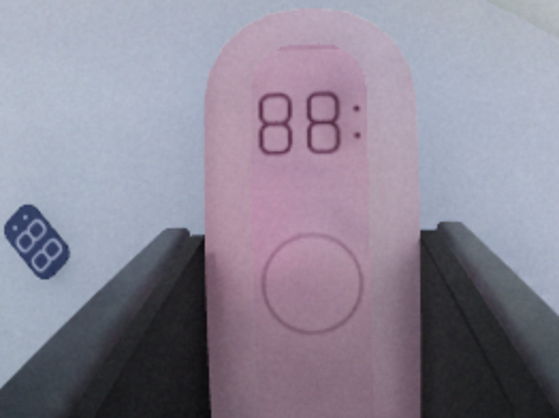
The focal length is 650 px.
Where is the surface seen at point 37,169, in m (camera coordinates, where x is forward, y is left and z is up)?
(0.149, 0.058, 0.011)

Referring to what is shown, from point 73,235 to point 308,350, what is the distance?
0.08 metres

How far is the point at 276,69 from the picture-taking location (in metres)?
0.09

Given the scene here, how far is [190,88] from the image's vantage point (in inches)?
5.84

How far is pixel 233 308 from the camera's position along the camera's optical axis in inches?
3.30

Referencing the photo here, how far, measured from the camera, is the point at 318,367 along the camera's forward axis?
0.08 m

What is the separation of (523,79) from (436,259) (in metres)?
0.09

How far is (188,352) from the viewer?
0.252 ft

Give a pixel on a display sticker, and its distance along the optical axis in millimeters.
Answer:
(24, 235), 147 millimeters

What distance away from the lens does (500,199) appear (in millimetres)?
142

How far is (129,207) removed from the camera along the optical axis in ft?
0.48

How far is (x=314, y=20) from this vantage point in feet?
0.28

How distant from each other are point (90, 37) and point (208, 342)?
95mm

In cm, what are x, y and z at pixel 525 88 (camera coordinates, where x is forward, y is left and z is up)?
(14.4, -5.7, 3.0)
